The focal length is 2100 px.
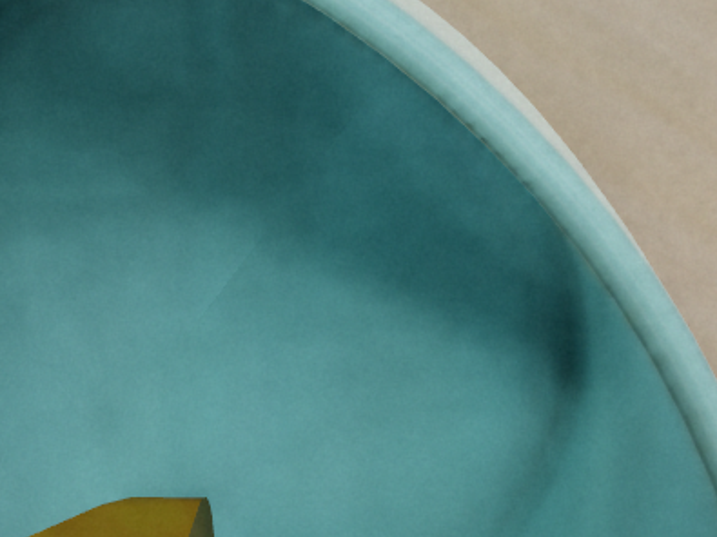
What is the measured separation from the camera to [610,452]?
16.0cm

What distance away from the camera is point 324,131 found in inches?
7.19

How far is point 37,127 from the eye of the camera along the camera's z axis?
0.18 m

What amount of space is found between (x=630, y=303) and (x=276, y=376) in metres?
0.10

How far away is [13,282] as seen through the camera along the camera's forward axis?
0.616ft

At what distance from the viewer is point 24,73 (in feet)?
0.60

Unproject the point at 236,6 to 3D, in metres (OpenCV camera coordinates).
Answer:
(-0.010, -0.023, 0.181)

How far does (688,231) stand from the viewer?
184 millimetres

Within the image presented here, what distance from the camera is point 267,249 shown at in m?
0.18

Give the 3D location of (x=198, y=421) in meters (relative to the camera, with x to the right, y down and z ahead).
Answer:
(-0.014, 0.014, 0.189)

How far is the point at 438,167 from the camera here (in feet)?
0.60

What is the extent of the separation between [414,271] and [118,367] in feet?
0.09

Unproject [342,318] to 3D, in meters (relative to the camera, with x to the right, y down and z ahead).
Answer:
(-0.001, 0.004, 0.186)

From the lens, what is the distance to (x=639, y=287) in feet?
0.27

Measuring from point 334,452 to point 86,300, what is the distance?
0.03 meters
